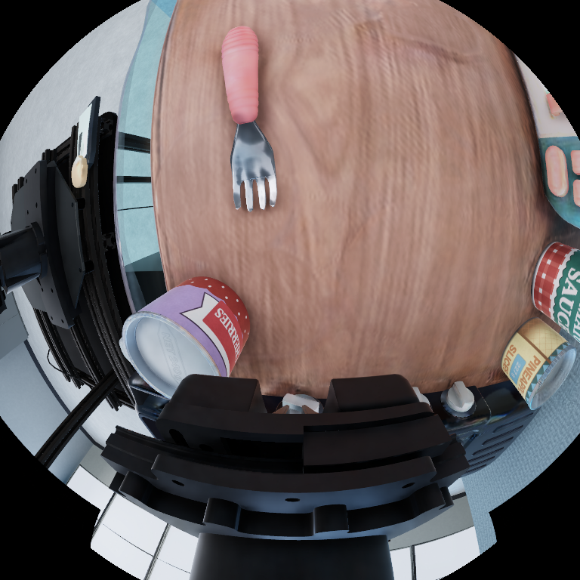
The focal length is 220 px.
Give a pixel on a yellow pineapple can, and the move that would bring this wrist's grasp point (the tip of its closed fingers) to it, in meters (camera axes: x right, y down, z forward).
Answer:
(522, 350), offset (0.194, -0.034, -0.033)

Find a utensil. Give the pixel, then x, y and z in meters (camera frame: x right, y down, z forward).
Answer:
(245,75), at (-0.024, -0.117, 0.081)

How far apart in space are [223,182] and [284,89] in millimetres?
69

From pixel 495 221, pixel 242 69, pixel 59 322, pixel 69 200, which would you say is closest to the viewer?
pixel 242 69

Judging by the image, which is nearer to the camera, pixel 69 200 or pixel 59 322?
pixel 69 200

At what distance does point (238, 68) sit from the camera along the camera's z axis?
7.8 centimetres

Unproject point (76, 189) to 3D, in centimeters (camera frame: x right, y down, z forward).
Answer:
(-22.9, -10.8, 14.6)

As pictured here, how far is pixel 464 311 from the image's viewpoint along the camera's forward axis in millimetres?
130

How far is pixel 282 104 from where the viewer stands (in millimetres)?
98

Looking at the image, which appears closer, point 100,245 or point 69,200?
point 69,200

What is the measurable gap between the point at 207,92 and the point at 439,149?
14.8cm

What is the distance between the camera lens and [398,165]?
104 mm

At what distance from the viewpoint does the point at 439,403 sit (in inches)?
5.75

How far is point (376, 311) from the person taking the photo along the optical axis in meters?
0.139

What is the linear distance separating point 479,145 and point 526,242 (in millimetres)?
84

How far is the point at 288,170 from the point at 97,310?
26.4 cm

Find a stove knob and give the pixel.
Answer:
(465,397)

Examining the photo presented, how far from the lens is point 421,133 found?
0.093 m

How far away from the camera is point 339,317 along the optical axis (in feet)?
0.471

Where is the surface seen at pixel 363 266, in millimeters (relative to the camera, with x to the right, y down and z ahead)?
(44, -14, 129)
